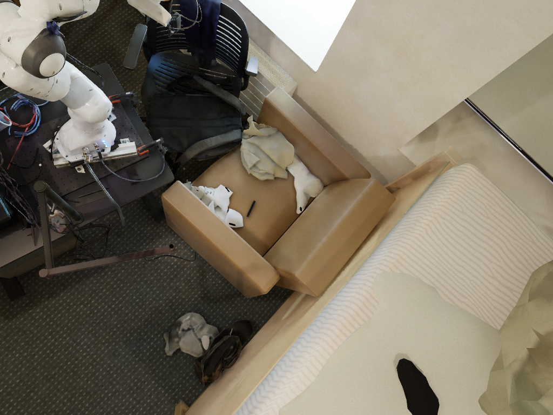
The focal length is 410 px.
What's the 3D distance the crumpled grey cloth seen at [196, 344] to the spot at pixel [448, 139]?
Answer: 5.4 ft
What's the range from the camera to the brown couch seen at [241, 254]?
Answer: 5.7 ft
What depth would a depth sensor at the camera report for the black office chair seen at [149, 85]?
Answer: 6.8 ft
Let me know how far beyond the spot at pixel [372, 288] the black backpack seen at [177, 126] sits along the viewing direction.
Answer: 2.4 ft
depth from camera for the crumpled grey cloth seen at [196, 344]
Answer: 7.1 ft
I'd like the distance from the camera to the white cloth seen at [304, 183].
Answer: 6.9 ft
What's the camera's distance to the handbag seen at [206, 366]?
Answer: 6.5 ft
